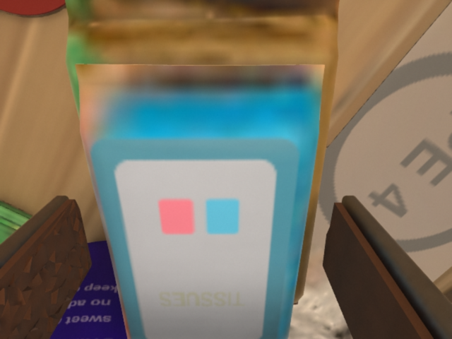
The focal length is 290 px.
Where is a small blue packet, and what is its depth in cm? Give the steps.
Pixel: (217, 240)
Opposite edges: (96, 201), (309, 201)
Size in pixels = 309 - 96 = 213 px
True size ≈ 5.0 cm
Distance from the camera = focal length · true size / size in pixels = 290 · 5.0 / 213 = 6.8 cm
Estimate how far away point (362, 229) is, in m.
0.072
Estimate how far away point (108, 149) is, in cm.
6.2
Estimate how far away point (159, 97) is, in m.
0.064
